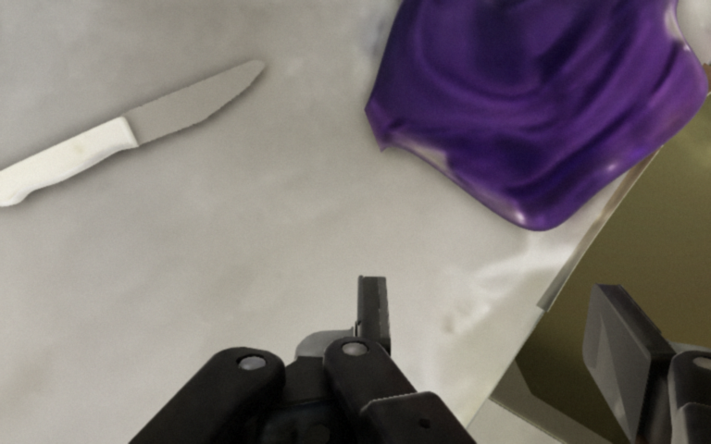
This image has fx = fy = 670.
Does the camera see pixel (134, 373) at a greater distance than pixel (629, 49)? Yes.
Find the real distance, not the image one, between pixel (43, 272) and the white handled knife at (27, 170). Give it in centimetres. 6.2 cm.
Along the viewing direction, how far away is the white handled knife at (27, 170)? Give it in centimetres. 36.7 cm.
